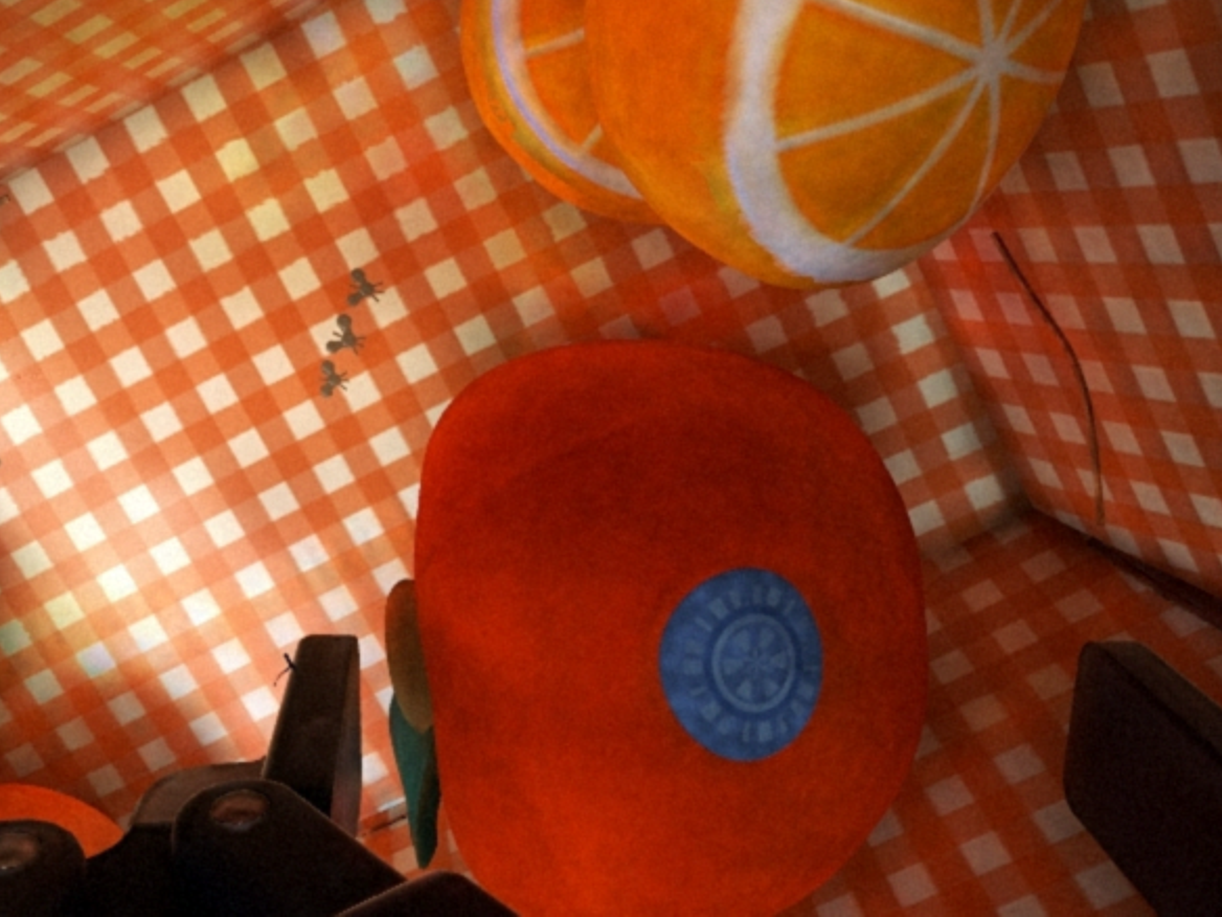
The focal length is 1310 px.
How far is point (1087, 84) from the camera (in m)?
0.157
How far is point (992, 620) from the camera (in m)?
0.207
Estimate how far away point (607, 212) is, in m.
0.177
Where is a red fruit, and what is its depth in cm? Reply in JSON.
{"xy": [697, 683], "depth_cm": 14.8}
